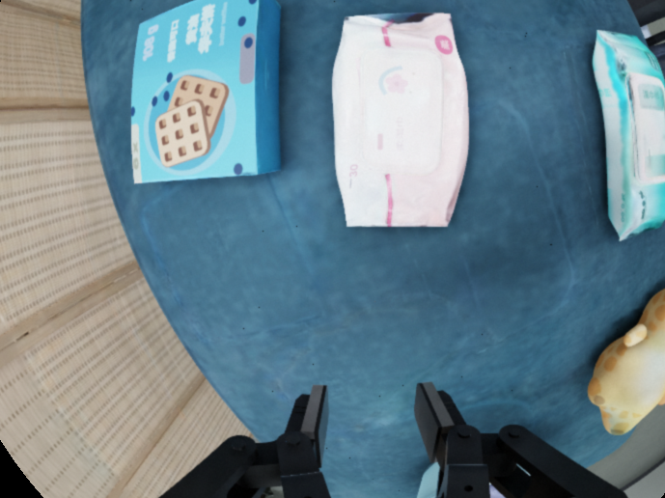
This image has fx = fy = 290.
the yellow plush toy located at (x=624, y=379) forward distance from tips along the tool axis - 6 centimeters
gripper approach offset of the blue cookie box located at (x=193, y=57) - 6 centimeters
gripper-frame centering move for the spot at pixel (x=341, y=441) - 3 centimeters to the left; 23 centimeters down
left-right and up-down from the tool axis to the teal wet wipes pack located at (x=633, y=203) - 24 centimeters to the right; 10 centimeters up
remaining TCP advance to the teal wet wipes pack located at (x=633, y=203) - 5 centimeters
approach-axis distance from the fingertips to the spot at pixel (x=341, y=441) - 20 centimeters
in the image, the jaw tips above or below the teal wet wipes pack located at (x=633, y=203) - below
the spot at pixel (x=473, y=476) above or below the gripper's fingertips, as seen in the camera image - below
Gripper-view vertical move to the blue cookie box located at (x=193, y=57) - up
